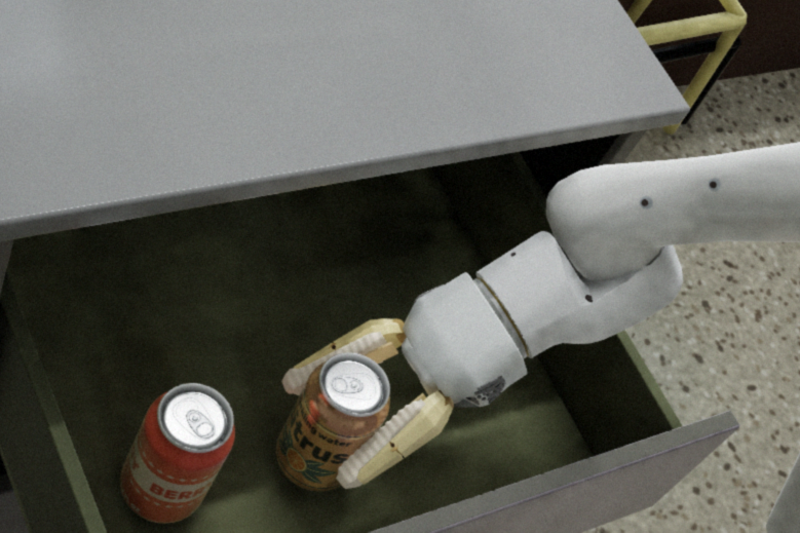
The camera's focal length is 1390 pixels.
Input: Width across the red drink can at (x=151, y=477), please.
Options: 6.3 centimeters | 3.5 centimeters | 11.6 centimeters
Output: 6.3 centimeters
